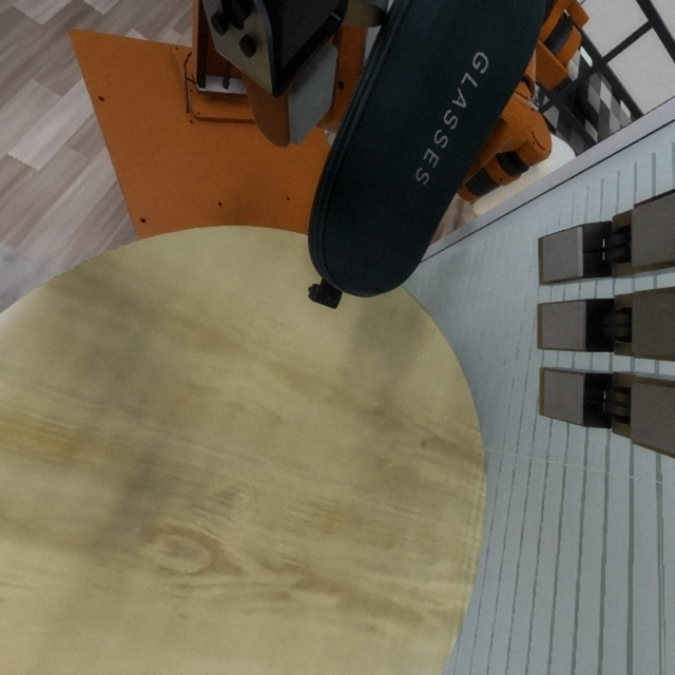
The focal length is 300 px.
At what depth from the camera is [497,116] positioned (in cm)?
14.8

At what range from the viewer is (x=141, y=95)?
712mm

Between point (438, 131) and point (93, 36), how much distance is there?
1.005 meters

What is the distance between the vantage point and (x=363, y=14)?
125 millimetres

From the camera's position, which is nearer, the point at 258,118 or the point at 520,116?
the point at 258,118

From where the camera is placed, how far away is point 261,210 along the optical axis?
0.798 meters

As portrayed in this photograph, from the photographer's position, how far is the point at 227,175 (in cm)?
77.2

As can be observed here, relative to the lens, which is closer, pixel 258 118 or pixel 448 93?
pixel 258 118

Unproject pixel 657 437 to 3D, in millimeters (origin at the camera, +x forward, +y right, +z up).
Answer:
(125, 132, -41)

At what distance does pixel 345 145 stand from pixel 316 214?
0.032 metres

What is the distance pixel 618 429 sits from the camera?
15.0 cm

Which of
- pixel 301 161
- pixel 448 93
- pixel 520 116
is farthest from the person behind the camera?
pixel 301 161

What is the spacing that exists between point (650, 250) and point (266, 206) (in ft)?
2.670

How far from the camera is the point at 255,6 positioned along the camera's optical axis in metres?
0.065

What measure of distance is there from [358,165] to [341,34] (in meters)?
0.165

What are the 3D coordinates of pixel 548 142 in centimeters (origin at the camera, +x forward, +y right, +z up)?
(37.2, 26.0, 23.9)

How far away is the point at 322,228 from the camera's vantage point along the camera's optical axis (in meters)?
0.149
